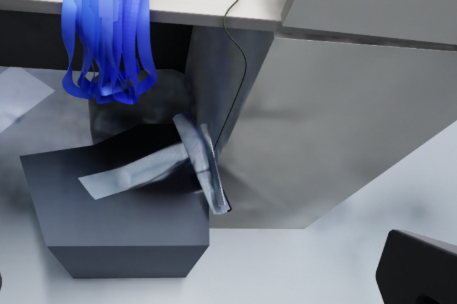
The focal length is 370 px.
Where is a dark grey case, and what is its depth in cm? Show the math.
Pixel: (110, 233)
Edges: (42, 232), (221, 185)
Apparent size = sqrt((221 - 42)**2 + (232 - 185)**2) = 185 px
Physical size ~ 34.2 cm
Depth = focal length * physical size / apparent size = 370 * 34.2 / 185 = 68.4 cm
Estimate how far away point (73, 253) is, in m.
0.741
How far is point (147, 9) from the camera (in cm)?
39.4
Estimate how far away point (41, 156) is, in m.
0.749
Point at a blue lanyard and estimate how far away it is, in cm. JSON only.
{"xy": [120, 38], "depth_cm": 40.1}
